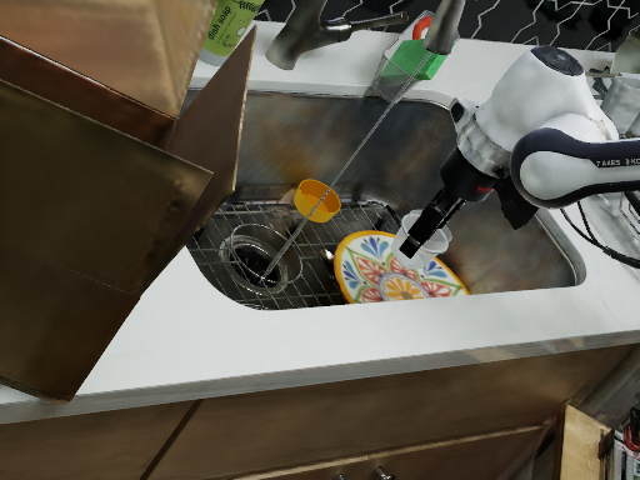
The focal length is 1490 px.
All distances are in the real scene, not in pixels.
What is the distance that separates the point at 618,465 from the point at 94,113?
1010mm

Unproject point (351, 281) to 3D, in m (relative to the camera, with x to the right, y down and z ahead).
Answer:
(0.049, 0.064, 2.276)

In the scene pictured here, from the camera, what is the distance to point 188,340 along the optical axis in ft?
5.530

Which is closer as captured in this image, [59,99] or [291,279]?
[59,99]

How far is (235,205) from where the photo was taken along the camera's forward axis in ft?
7.520

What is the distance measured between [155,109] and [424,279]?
32.82 inches

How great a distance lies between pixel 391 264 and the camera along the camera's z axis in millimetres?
2374

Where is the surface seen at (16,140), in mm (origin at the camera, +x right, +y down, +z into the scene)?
(-270, -89, 1332)

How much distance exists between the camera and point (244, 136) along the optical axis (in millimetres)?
2227

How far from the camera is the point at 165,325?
1.684 meters

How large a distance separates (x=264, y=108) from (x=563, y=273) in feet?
1.714

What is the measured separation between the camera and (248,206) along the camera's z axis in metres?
2.311

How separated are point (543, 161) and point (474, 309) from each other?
29.5cm

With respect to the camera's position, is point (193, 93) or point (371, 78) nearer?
point (193, 93)

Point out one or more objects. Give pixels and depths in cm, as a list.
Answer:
- sink grid (195,238): 221.9 cm

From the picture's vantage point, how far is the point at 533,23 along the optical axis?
8.682ft

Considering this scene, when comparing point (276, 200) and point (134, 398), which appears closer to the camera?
point (134, 398)

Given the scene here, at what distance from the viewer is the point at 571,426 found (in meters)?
2.299
